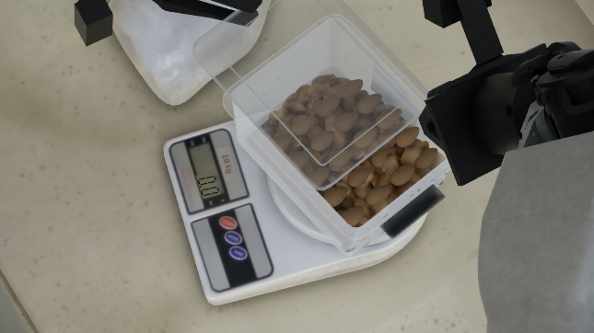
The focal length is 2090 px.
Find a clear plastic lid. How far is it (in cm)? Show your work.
Pixel: (323, 130)
Edge pixels: (256, 126), (366, 25)
Apparent span = sqrt((366 - 256)^2 + (126 - 25)^2) = 149 px
Real span: about 12.8 cm
Depth = focal length * real span / apparent span = 2090 * 12.8 / 149 = 179.5 cm
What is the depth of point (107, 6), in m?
1.689
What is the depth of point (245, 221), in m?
1.769
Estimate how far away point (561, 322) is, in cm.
123.5
